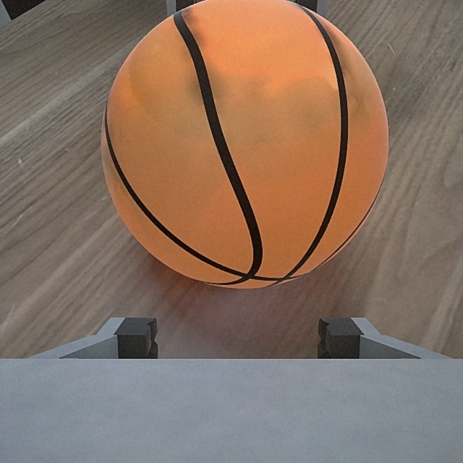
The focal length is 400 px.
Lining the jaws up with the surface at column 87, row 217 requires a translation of 8.6 centimetres left and 2.8 centimetres up.
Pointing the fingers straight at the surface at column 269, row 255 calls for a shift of 1.1 centimetres right and 2.7 centimetres up.
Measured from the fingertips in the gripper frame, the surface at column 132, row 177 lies 3.5 centimetres left, 5.3 centimetres up and 0.8 centimetres forward.
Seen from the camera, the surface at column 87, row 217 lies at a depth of 23.3 centimetres.
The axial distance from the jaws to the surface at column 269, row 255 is 0.6 centimetres.
